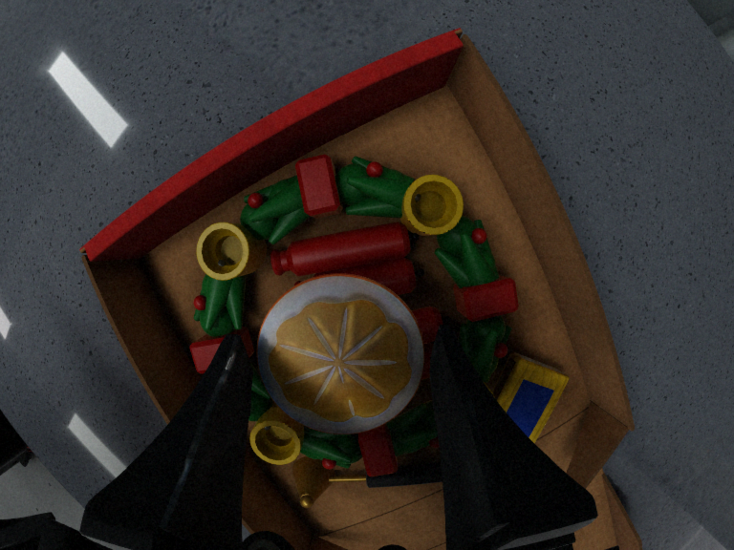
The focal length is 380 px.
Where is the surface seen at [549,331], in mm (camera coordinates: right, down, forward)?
(94, 29, 178)

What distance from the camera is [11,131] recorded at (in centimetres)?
17.0

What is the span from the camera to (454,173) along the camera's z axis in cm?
17.1

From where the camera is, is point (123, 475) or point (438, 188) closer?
point (123, 475)

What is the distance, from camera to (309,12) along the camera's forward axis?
0.543ft

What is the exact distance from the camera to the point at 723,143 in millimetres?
169

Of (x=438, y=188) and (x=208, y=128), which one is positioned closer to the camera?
(x=438, y=188)

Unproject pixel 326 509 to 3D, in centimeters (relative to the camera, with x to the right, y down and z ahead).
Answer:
(-2.3, 13.5, 18.8)

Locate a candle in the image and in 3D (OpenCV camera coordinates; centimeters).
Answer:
(302,255), at (-2.7, -0.8, 15.9)

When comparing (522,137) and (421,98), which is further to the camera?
(421,98)

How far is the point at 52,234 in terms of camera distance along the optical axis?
6.95 inches

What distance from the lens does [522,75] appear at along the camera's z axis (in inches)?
6.63

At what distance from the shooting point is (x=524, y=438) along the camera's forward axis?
75 mm

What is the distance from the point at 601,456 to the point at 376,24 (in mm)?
249

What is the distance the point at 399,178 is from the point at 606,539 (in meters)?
0.295

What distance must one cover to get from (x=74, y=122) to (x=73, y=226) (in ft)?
0.216

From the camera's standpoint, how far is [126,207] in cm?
17.5

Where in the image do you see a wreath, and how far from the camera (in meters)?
(431,197), 0.159 meters

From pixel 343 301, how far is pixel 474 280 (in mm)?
65
